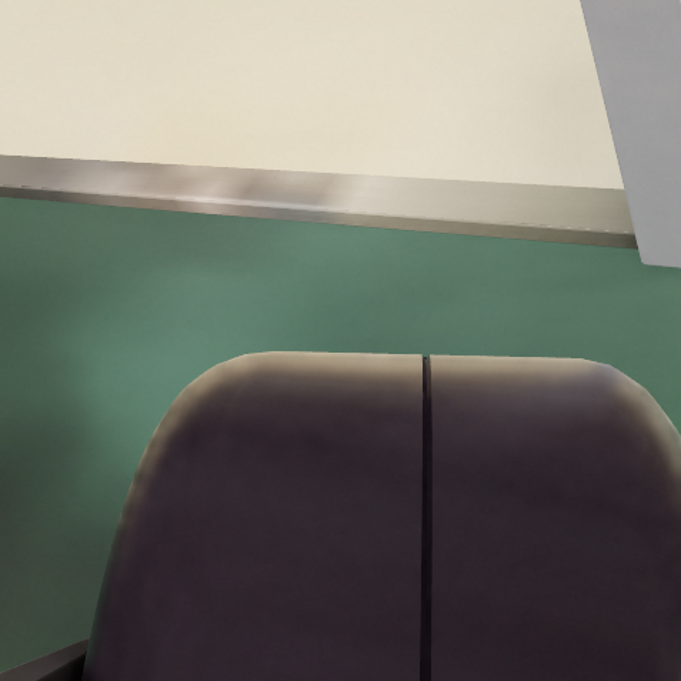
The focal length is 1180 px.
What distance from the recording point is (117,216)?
2.007ft

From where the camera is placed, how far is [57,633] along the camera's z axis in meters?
0.438

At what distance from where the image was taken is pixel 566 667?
123 mm

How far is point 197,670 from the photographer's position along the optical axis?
0.125 meters

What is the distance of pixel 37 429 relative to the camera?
521 millimetres

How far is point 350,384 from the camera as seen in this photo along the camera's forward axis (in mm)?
163

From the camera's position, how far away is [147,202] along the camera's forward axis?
604 mm

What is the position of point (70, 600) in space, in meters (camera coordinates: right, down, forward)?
(-0.101, 0.098, 0.447)

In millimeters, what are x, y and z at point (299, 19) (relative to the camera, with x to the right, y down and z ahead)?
(-23, -183, 682)

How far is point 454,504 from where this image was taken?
0.138 metres

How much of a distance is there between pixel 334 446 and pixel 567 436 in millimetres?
30

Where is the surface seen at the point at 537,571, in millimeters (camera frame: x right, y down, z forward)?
(22, 26, 131)

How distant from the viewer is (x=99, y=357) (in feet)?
1.770
